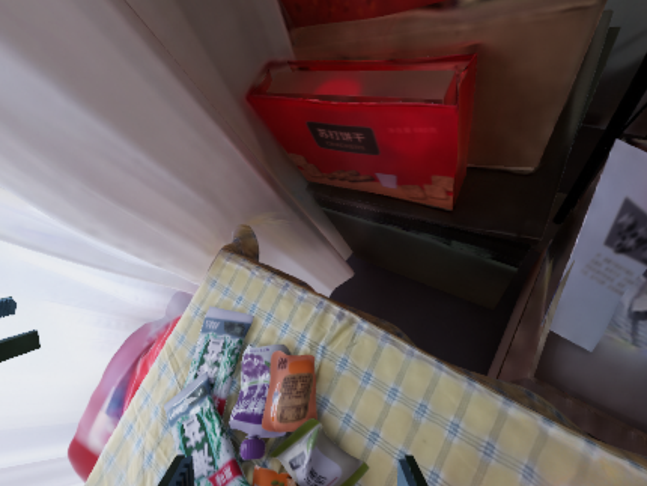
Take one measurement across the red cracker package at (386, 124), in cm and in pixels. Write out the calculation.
Physical size ≈ 33.2 cm
Opposite edges: (260, 114), (470, 131)
Apparent size = √((470 - 260)² + (131 - 114)²) = 211 px
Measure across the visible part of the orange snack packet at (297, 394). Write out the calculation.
Physical size ≈ 5.4 cm
Opposite edges: (268, 390), (315, 397)
Apparent size = √((315 - 268)² + (397 - 390)²) = 48 px
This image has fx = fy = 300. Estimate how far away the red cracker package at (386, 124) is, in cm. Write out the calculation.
Distance from the camera = focal length · physical size / apparent size = 300 · 33.2 / 211 = 47.2 cm
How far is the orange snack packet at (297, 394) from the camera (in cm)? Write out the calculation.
Distance from the camera = focal length · physical size / apparent size = 300 · 5.4 / 48 = 33.8 cm
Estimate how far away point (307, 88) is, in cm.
44.9
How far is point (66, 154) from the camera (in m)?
0.313
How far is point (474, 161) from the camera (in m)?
0.525
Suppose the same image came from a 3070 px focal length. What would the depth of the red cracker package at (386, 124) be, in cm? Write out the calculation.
Distance from the camera = focal length · physical size / apparent size = 3070 · 33.2 / 211 = 483.1 cm
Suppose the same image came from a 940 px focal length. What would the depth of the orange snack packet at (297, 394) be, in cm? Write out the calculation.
Distance from the camera = focal length · physical size / apparent size = 940 · 5.4 / 48 = 105.8 cm
